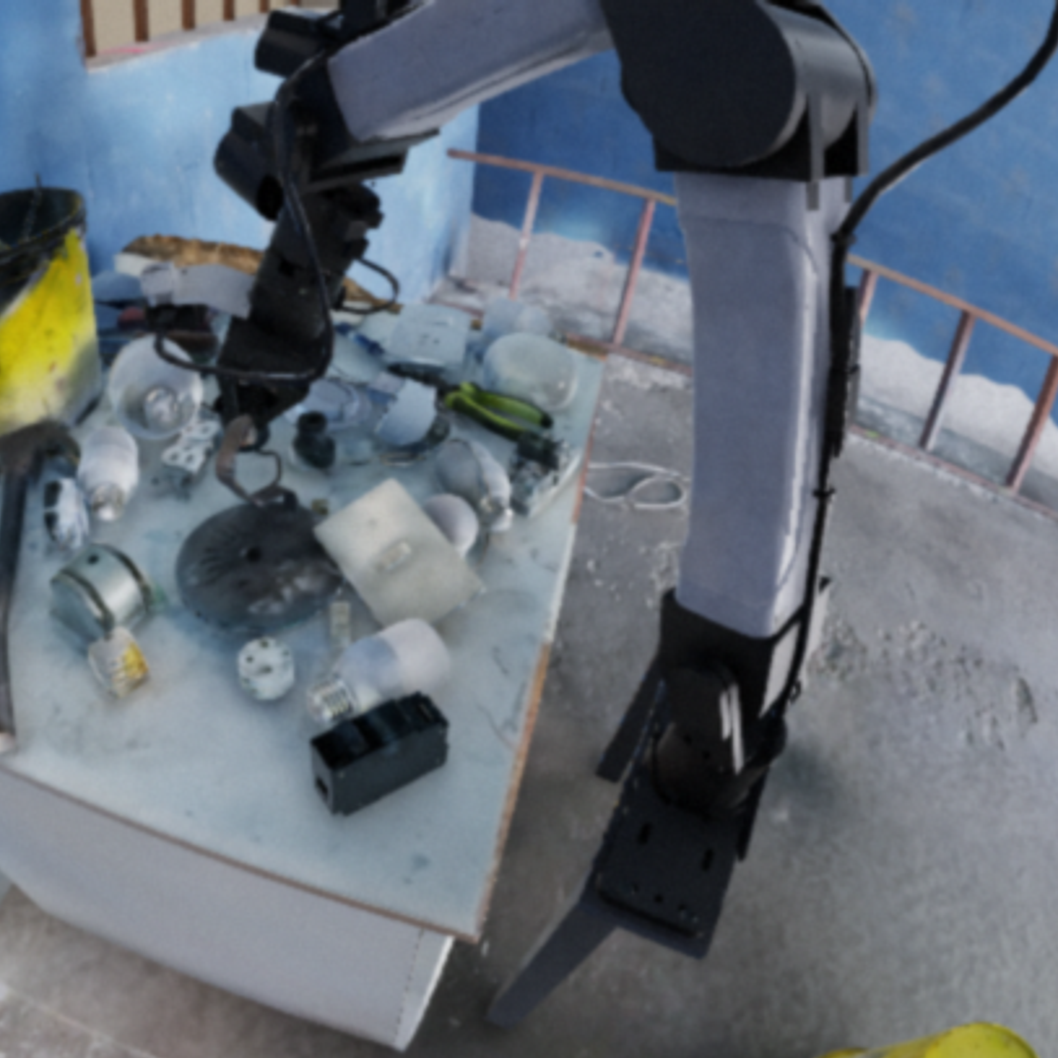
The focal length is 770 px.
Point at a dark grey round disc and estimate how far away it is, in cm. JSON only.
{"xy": [269, 557], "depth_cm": 53.3}
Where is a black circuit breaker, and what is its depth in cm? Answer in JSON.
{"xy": [362, 755], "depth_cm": 38.4}
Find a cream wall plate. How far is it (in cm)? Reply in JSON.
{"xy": [375, 544], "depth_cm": 52.2}
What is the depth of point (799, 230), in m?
0.214
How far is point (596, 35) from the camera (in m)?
0.230
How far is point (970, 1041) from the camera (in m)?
0.651
